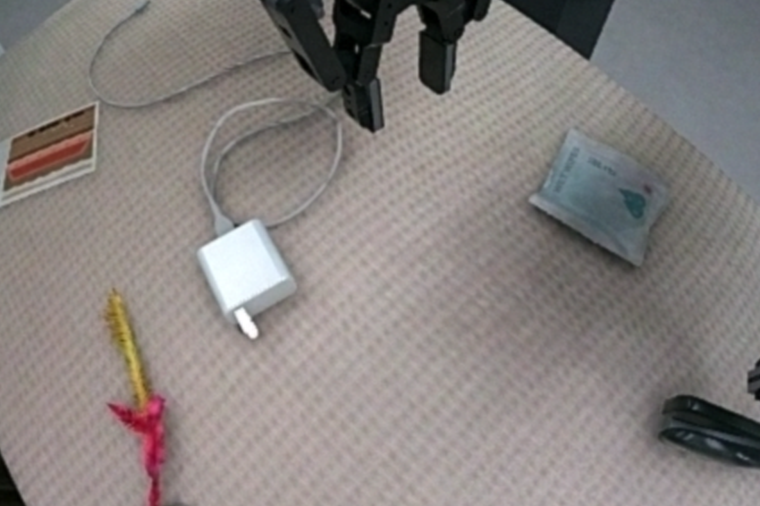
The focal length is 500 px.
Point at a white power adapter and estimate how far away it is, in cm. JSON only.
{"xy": [253, 285], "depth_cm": 30.4}
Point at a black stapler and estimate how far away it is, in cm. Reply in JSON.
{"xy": [757, 451], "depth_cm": 26.9}
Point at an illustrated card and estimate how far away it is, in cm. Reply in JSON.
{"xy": [24, 161], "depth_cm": 36.2}
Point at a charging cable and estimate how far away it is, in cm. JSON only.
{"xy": [319, 106], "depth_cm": 36.2}
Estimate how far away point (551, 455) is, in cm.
29.8
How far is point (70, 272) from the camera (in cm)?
32.5
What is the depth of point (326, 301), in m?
0.33
